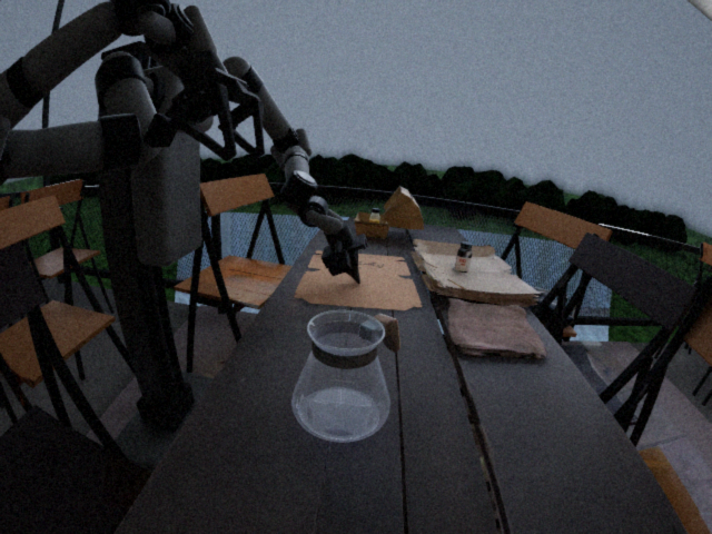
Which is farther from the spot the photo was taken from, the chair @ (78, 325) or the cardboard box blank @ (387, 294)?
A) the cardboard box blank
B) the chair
B) the chair
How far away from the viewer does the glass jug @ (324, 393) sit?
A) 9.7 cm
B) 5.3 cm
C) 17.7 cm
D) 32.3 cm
D) 32.3 cm
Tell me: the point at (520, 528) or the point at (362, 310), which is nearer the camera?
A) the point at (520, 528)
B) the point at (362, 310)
A) the point at (520, 528)
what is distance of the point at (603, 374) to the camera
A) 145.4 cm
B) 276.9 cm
A) 145.4 cm
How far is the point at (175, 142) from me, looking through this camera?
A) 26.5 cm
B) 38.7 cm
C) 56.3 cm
C) 56.3 cm
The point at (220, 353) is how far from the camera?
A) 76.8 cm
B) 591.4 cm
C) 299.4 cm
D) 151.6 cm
D) 151.6 cm
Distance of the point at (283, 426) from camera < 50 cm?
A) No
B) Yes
B) Yes
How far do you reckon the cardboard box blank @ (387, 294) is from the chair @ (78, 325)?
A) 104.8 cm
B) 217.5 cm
A) 104.8 cm
